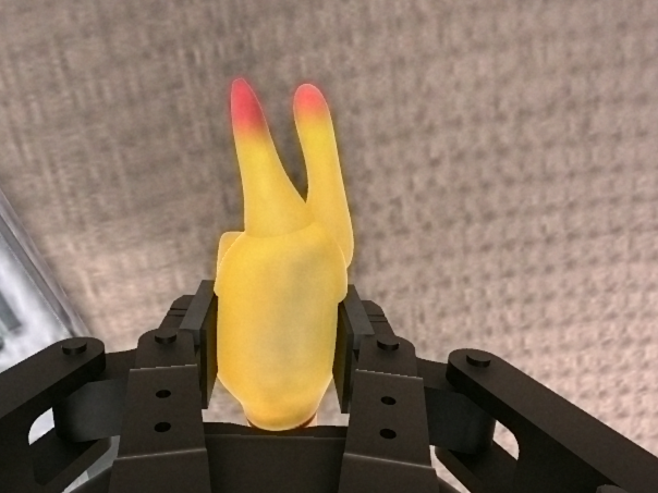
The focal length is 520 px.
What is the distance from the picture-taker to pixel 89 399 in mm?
103

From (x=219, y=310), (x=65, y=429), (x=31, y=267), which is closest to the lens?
(x=65, y=429)

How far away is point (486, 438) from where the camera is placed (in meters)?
0.112

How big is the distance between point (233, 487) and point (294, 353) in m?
0.064

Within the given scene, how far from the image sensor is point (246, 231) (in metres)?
0.142

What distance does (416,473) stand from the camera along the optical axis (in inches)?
2.63

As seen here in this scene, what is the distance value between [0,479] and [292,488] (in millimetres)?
51

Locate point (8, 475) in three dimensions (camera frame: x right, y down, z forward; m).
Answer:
(-0.056, 0.039, 0.083)

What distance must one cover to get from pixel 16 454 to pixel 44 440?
21 mm

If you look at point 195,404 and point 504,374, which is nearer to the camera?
point 195,404

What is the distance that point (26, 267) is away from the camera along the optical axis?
160 mm

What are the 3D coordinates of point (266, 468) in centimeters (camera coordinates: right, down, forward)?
(-1.0, 3.4, 7.7)

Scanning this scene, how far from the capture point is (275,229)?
0.136 meters

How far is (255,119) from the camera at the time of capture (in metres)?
0.130

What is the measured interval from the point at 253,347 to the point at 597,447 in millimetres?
79

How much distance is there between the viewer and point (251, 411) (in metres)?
0.153

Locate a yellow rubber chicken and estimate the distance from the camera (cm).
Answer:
[278,270], 13.3 cm

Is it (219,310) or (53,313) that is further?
(53,313)
